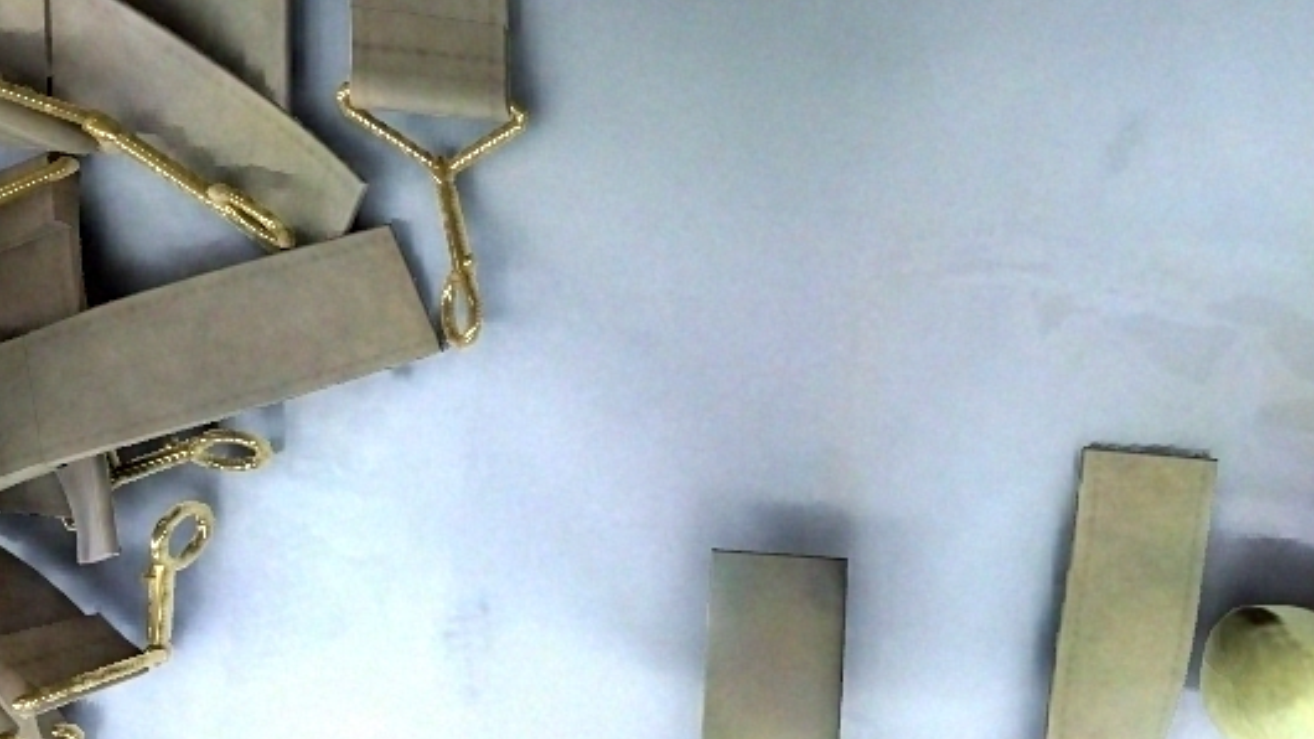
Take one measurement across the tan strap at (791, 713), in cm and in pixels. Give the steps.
Real span ≈ 3.4 cm
Edges: (702, 710), (840, 716)
Apparent span = √((840 − 702)² + (716 − 710)²) = 138 px
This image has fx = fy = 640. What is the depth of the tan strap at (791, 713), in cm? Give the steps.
Depth = focal length × real span ÷ apparent span = 640 × 3.4 ÷ 138 = 15.8 cm
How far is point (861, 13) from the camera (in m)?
0.154
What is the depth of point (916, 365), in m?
0.167
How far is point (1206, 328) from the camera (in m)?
0.162
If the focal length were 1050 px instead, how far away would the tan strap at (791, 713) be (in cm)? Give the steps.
Depth = focal length × real span ÷ apparent span = 1050 × 3.4 ÷ 138 = 25.9 cm
